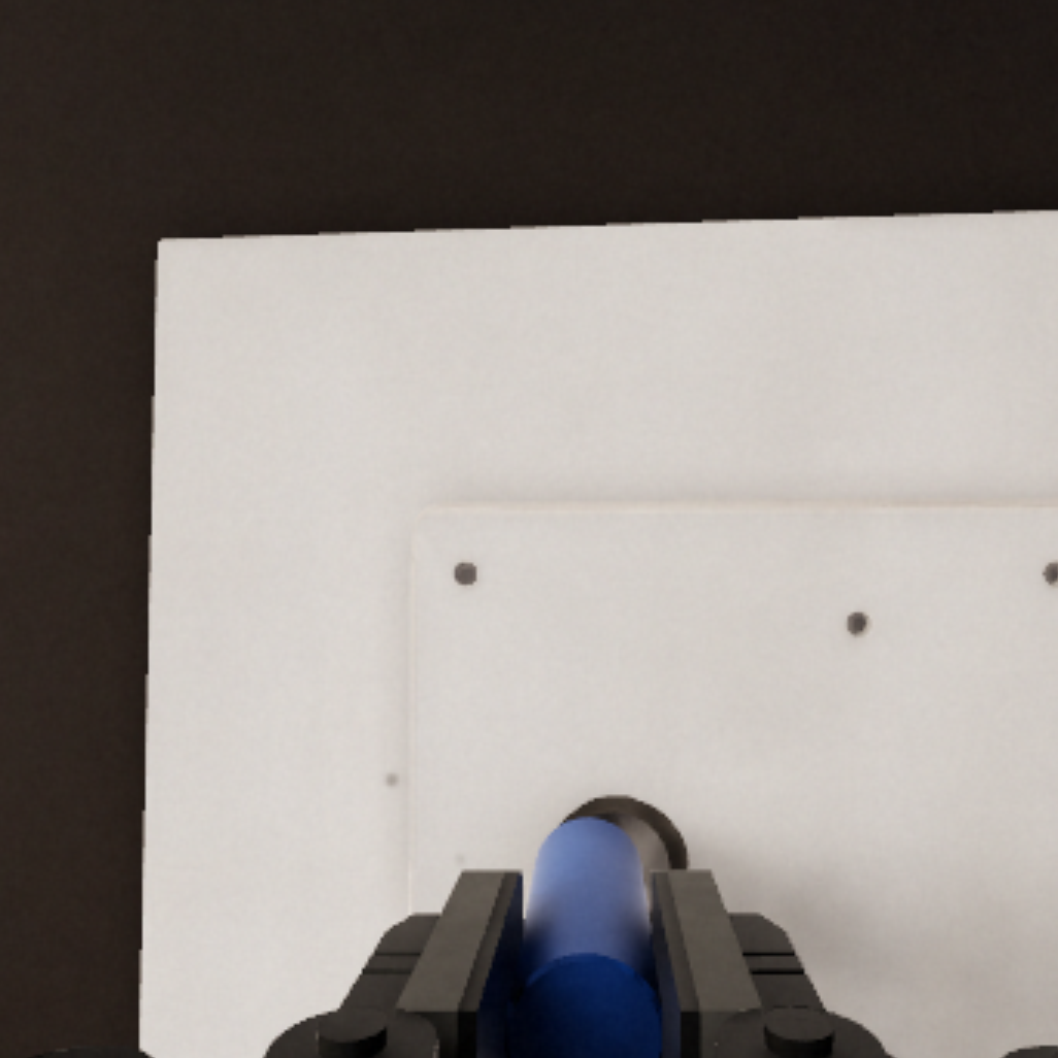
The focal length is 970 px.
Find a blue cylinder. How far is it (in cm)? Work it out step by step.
Location: (598, 920)
Edge pixels: (516, 968), (655, 968)
Size in the image = 655 - 516 = 139 px
True size ≈ 1.4 cm
Depth = focal length × true size / size in the image = 970 × 1.4 / 139 = 9.8 cm
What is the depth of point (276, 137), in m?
0.176
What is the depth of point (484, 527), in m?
0.153
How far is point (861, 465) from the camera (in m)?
0.156
